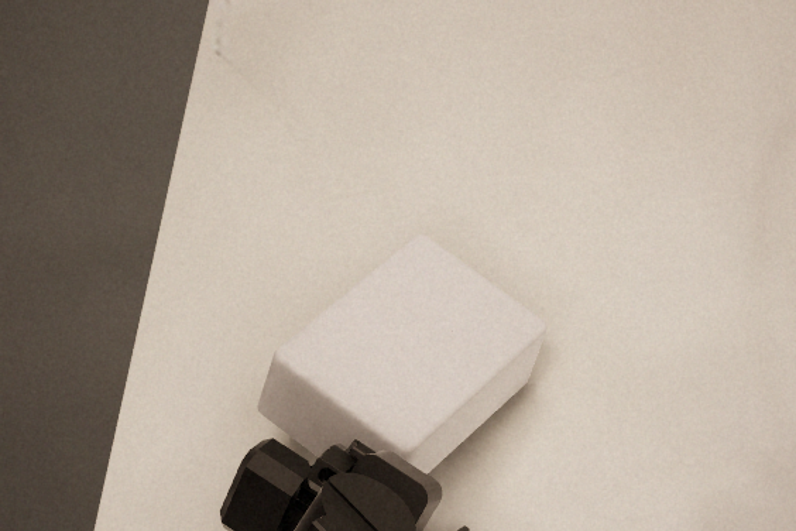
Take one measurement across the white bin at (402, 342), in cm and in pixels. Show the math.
Physical span: about 11.6 cm
Edge pixels: (338, 298), (466, 437)
Span in the image = sqrt((466 - 338)^2 + (437 - 298)^2) = 189 px
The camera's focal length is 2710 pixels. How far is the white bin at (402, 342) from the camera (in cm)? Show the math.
Depth = focal length * physical span / span in the image = 2710 * 11.6 / 189 = 166.3 cm
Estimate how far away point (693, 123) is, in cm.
182.0
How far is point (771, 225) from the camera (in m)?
1.786
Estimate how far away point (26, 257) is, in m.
2.593
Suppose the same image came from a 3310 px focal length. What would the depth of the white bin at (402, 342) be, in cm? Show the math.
Depth = focal length * physical span / span in the image = 3310 * 11.6 / 189 = 203.2 cm
